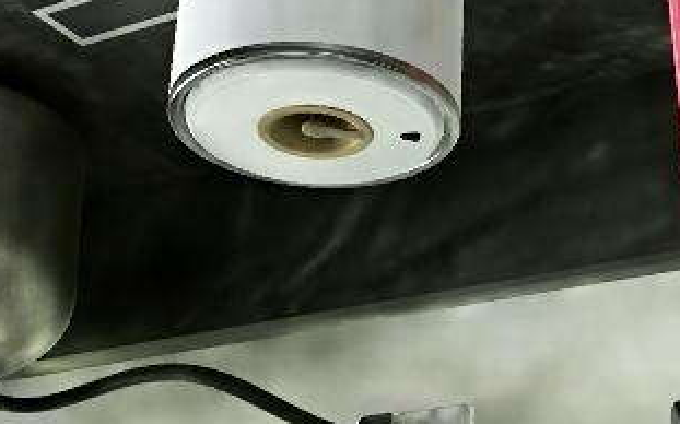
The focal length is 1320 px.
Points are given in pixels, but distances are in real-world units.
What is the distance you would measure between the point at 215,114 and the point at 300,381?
0.32m

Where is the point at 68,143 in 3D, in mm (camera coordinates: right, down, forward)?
(-137, -36, 699)

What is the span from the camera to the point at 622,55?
0.62 metres

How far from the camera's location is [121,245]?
0.79 meters

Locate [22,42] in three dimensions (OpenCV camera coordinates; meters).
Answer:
(-0.148, -0.080, 0.647)

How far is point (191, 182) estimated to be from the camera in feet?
2.54

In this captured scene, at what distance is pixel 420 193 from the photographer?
0.68 meters

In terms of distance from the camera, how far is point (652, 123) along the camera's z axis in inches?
24.57

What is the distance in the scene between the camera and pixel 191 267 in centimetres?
75.1

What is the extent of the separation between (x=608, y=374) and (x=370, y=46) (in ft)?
0.93

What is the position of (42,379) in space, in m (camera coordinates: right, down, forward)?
(-0.174, 0.099, 0.813)

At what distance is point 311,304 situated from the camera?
0.69m

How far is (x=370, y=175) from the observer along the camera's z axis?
45.2cm

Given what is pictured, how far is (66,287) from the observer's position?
0.68 meters
